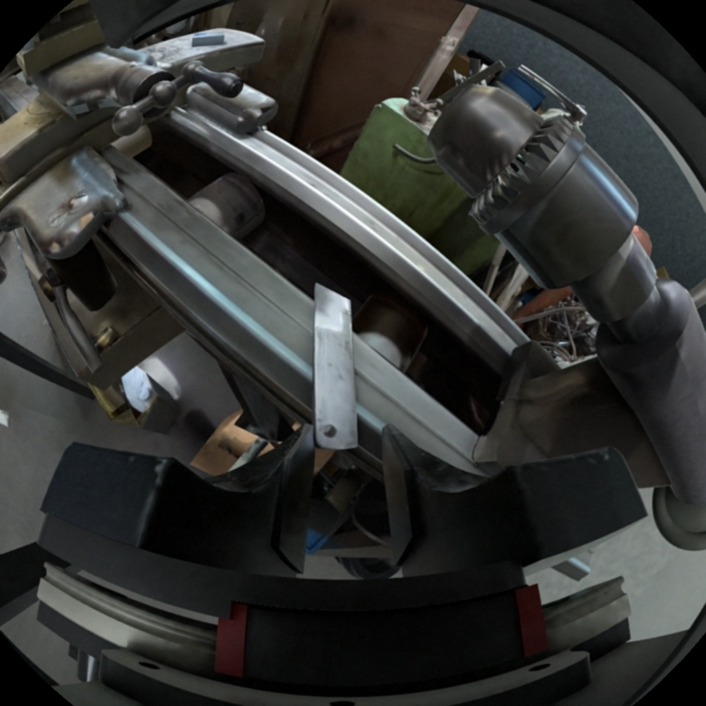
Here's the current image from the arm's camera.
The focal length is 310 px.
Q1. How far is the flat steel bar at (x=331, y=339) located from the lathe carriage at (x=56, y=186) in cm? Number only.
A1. 22

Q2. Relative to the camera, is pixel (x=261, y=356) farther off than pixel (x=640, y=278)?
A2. Yes.

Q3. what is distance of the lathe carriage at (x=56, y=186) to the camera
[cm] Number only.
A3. 12

